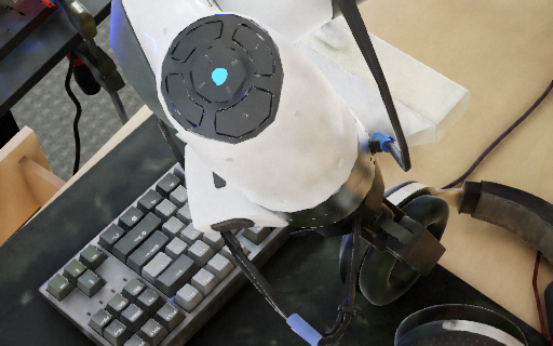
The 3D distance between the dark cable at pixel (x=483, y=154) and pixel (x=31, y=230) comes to 428 mm.
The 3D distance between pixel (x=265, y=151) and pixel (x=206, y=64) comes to 56 mm.
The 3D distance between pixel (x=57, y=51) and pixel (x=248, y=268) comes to 530 mm.
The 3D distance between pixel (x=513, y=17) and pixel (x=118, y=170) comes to 434 mm.
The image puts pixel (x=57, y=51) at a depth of 1161 mm.
